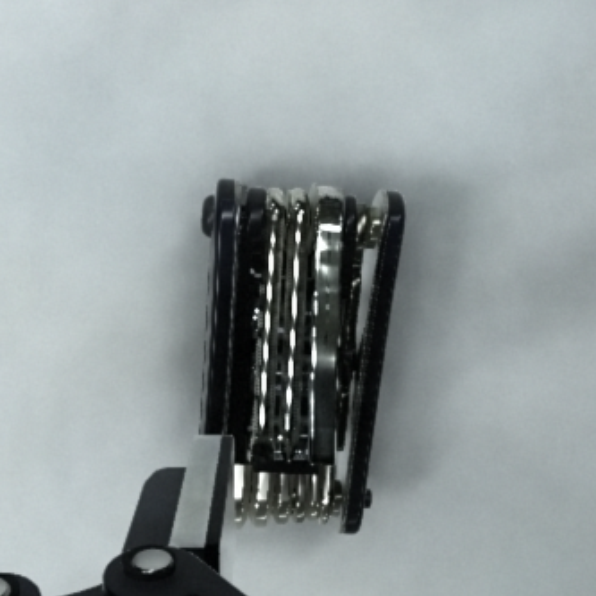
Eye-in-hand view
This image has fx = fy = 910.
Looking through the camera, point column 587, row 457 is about two hundred fifty-two millimetres away.
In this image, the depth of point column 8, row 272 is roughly two hundred twenty-nine millimetres.
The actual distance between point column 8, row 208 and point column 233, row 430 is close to seventy-eight millimetres.
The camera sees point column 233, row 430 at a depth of two hundred twenty millimetres.
